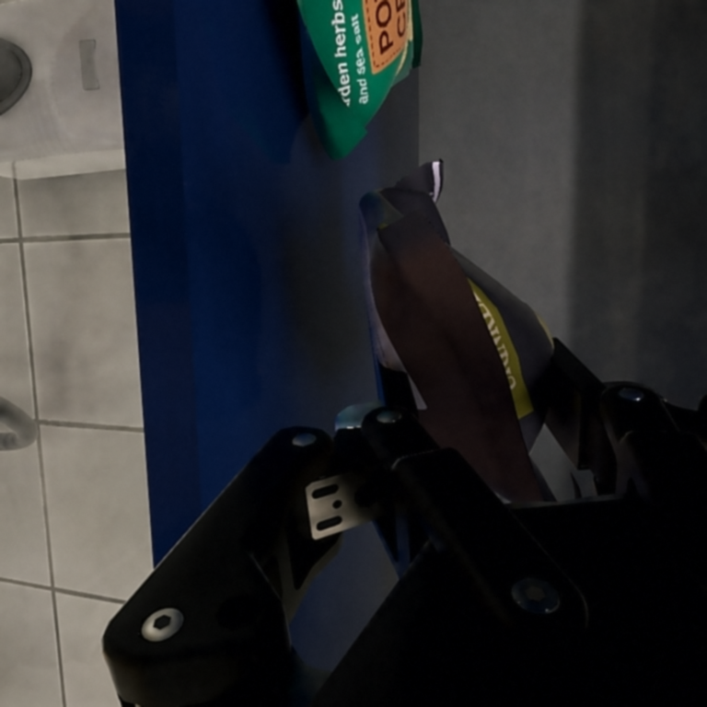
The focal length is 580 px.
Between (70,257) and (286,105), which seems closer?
(286,105)

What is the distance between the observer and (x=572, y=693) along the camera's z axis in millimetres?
65

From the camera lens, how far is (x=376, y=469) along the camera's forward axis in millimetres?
119

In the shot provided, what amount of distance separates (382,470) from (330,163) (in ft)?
0.655

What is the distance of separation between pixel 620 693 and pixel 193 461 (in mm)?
136

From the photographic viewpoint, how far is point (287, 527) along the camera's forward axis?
0.122m

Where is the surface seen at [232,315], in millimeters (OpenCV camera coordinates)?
(-40, -13, 192)

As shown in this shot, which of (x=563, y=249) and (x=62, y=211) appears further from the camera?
(x=62, y=211)

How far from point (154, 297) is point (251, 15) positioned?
0.348ft

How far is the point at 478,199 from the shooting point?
45.6cm

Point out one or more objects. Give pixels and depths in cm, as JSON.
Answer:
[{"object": "faucet spout", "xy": [7, 441], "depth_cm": 55.0}]

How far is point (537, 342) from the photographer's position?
145 millimetres

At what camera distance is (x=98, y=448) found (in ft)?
2.075

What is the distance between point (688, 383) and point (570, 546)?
15.92 inches

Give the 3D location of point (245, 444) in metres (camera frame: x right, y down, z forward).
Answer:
(-0.038, 0.032, 0.203)

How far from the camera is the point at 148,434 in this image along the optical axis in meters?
0.180

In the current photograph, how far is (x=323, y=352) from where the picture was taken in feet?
0.897

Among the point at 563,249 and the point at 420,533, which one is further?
the point at 563,249
